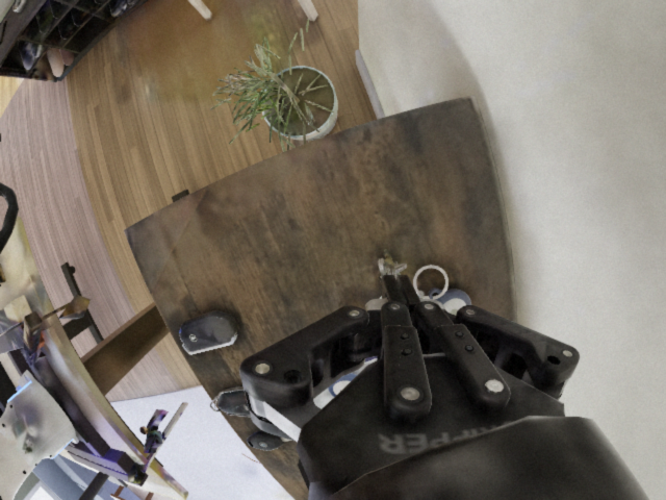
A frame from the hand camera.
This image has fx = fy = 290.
planar TCP move to the key fob at 213,327 - 6.0 inches to the left, then 2.9 inches down
tool tip to the key fob at 213,327 along axis - 2.4 inches
